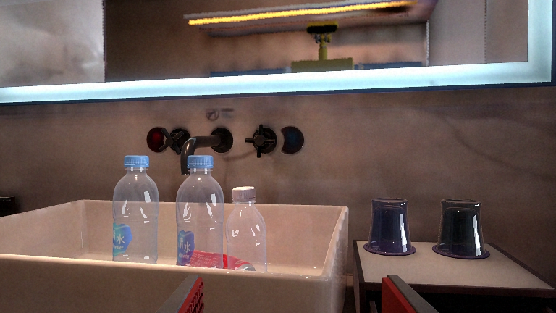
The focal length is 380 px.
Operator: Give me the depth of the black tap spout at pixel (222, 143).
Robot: 84.1 cm.
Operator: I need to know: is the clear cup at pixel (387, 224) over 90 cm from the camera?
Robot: No.
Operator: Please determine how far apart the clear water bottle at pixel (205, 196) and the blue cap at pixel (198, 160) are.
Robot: 4.7 cm.
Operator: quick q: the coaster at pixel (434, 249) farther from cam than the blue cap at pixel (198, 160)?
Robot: Yes.
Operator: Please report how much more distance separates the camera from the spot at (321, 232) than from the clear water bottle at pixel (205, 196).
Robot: 24.3 cm.
